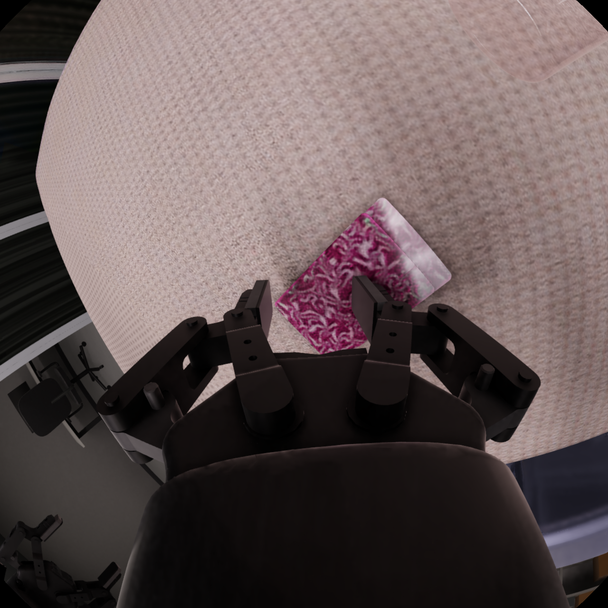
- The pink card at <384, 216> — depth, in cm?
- 13.6cm
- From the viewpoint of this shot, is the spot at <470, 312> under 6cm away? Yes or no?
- no
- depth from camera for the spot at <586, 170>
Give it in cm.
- 7.9cm
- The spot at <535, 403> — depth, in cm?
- 14.1cm
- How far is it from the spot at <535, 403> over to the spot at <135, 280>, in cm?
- 36.8cm
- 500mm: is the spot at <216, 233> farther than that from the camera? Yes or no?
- no
